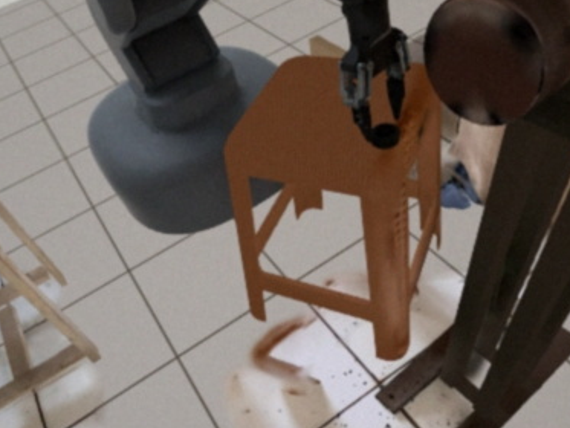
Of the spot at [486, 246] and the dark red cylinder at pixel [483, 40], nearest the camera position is the dark red cylinder at pixel [483, 40].
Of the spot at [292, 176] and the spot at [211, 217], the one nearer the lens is the spot at [292, 176].
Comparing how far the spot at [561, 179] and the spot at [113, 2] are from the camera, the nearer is the spot at [561, 179].
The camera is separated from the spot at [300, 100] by 31.0 in.
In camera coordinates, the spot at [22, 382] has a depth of 38.4 in.
